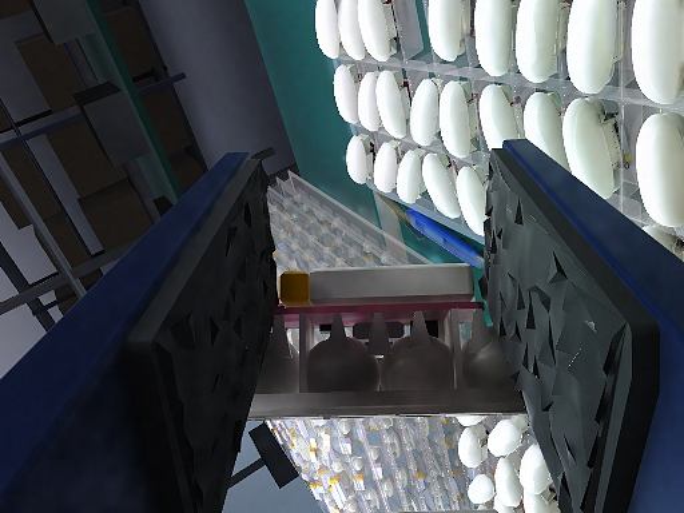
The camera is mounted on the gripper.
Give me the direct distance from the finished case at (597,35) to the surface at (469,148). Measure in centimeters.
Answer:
around 16.1 centimeters
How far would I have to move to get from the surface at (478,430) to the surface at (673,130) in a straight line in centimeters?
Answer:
around 35.3 centimeters
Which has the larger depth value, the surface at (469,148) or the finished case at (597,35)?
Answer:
the surface at (469,148)
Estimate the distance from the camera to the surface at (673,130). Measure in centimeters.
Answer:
around 28.9 centimeters
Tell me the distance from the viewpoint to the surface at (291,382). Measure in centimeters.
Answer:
around 8.9 centimeters
